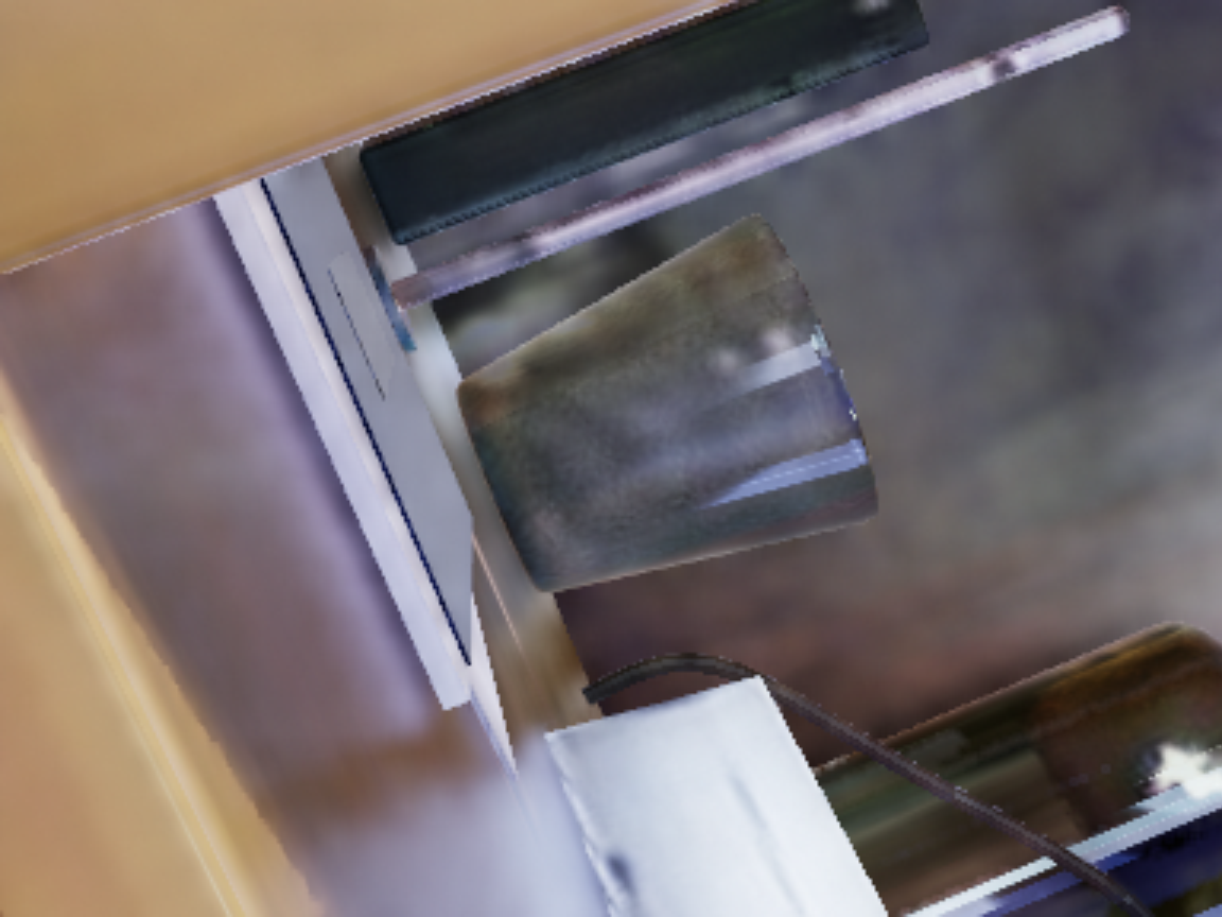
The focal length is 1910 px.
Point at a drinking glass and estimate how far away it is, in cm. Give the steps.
Pixel: (618, 399)
Edge pixels: (611, 295), (715, 556)
Size in pixels = sqrt((715 - 611)^2 + (556 - 295)^2) = 281 px
True size: about 6.0 cm
Distance = focal length * true size / size in pixels = 1910 * 6.0 / 281 = 40.8 cm
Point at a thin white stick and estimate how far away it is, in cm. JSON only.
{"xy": [806, 141], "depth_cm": 32.3}
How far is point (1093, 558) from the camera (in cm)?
51.6
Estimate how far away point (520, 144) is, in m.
0.408
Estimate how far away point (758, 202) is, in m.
0.476
